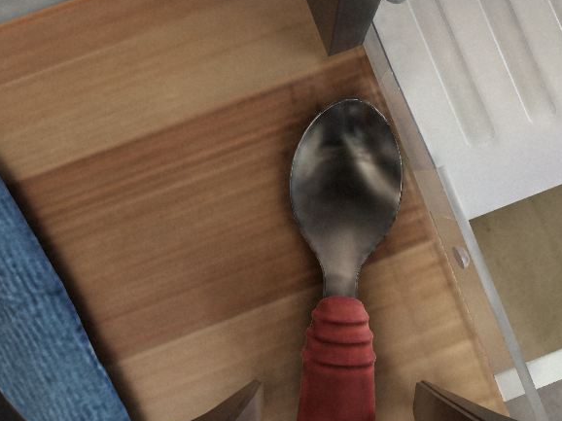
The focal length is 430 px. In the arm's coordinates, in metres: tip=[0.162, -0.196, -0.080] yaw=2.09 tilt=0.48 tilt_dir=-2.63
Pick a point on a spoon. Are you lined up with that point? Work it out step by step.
Spoon: at (328, 202)
Going straight down, the gripper lands at: (337, 384)
Offset right in the picture ≈ -0.002 m
Offset up in the picture ≈ 0.052 m
Picture right, in the arm's axes = (cos(yaw), sin(yaw)) = (cos(2.09), sin(2.09)) = (-0.496, 0.868)
Picture up, in the arm's axes = (-sin(yaw), cos(yaw)) = (-0.868, -0.496)
Move = offset right × picture right + offset up × picture up = -0.002 × (-0.496, 0.868) + 0.052 × (-0.868, -0.496) = (-0.044, -0.028) m
New position = tip + move = (0.162, -0.196) + (-0.044, -0.028) = (0.118, -0.224) m
Length of the move = √((-0.044)² + (-0.028)²) = 0.052 m
Lined up (within 0.02 m)? 0.052 ≥ 0.02, so no
